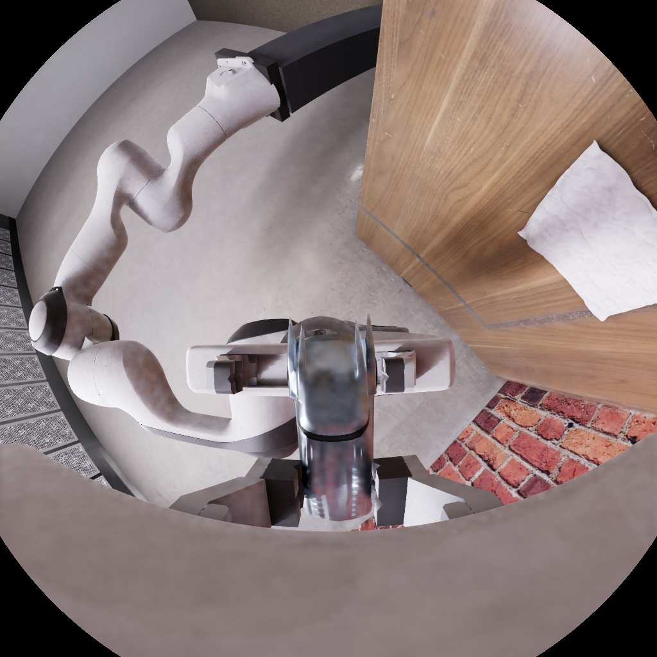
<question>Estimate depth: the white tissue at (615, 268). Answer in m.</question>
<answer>Around 0.185 metres</answer>
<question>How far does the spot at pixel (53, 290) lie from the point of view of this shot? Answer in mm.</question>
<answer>Around 288 millimetres</answer>
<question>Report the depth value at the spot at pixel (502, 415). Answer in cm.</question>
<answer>Around 66.5 centimetres</answer>
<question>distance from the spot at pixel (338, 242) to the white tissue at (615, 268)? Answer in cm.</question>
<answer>Around 81.1 centimetres</answer>
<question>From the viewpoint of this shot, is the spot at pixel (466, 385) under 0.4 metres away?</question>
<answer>Nope</answer>
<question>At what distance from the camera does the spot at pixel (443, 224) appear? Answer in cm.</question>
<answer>Around 46.0 centimetres</answer>
